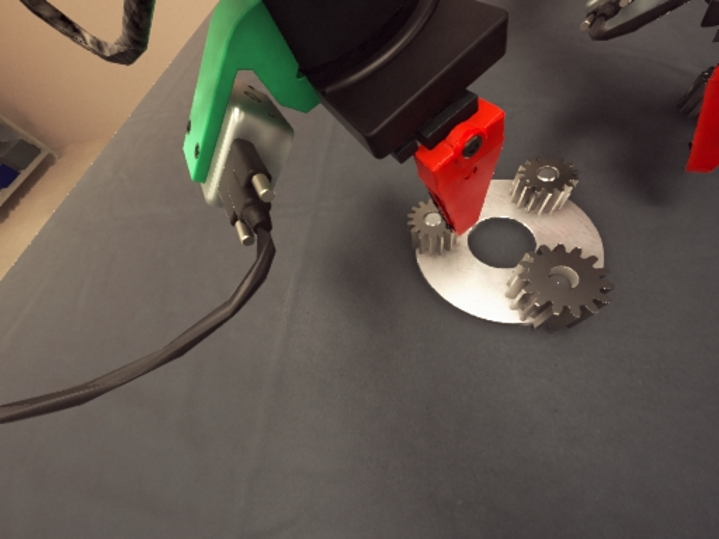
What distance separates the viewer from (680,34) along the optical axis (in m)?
0.290

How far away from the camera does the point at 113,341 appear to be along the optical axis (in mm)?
270

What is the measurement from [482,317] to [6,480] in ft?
1.377

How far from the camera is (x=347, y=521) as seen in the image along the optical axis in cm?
16.2

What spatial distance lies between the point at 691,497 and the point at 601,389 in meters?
0.055

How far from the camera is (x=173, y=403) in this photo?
224mm

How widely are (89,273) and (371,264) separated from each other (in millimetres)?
360

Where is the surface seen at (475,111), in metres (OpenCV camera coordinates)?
(0.038, -0.052, 0.086)

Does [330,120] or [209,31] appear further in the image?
[330,120]

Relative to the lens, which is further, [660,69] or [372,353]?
[660,69]

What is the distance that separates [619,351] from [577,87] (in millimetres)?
287

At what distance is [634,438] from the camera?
0.494 feet

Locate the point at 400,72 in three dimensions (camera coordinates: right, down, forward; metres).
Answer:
(0.013, -0.061, 0.081)

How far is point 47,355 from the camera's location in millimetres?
281

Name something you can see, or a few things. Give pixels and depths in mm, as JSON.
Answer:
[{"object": "gear", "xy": [546, 194], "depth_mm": 199}]

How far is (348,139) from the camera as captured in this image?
0.336 meters

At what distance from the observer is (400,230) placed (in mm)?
253

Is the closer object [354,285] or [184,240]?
[354,285]
